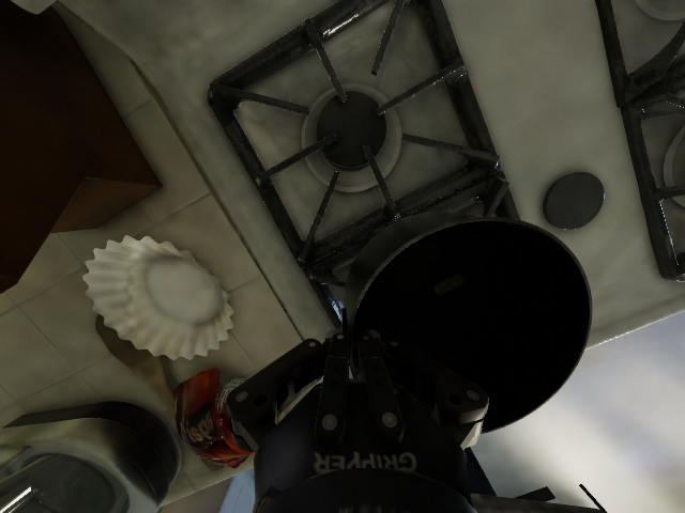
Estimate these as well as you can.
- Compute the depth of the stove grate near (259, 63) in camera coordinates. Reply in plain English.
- Estimated at 23.1 cm.
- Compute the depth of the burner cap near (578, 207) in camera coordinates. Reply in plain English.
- Estimated at 25.5 cm.
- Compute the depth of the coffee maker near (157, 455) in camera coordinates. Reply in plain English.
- Estimated at 29.4 cm.
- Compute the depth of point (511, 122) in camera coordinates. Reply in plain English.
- Estimated at 24.3 cm.
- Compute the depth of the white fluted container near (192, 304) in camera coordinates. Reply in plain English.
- Estimated at 27.8 cm.
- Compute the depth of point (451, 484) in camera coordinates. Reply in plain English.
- Estimated at 7.5 cm.
